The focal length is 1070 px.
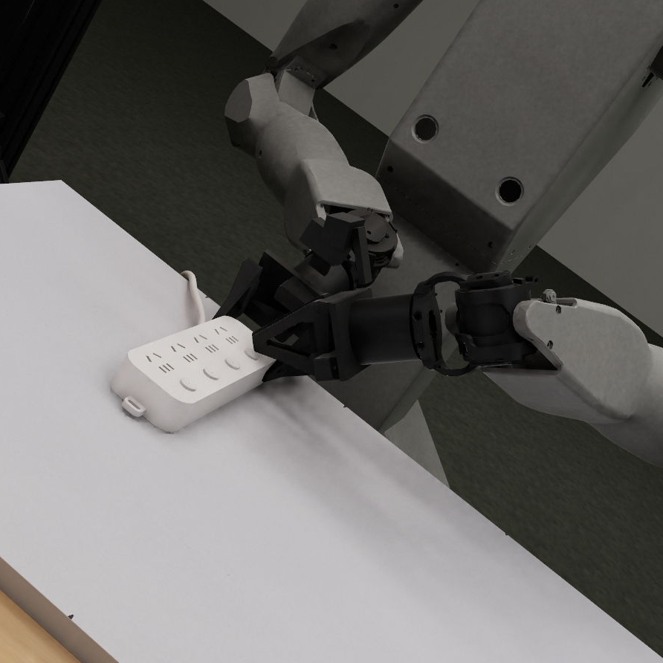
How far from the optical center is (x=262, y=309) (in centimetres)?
105.3

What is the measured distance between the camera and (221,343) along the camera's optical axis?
945mm

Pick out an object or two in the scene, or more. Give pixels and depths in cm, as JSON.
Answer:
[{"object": "white power strip", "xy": [145, 384], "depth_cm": 82.1}]

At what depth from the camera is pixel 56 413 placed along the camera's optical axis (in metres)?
0.764

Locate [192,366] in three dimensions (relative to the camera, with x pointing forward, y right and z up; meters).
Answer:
(0.875, -0.114, -0.029)

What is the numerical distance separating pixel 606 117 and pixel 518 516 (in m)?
1.801

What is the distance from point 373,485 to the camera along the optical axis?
3.146 feet

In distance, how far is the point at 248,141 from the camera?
4.650 feet

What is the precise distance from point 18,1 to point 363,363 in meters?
1.904

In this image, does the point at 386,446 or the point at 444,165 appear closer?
the point at 386,446

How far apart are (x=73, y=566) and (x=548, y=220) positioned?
877 millimetres

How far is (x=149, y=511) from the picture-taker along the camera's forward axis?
28.80 inches

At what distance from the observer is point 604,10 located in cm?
112.4

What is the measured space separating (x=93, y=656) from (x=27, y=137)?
1.711 meters

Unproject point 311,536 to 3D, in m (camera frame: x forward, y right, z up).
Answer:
(0.826, -0.015, -0.158)

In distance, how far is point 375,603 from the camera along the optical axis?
2.620 feet

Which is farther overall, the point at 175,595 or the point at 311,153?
the point at 311,153
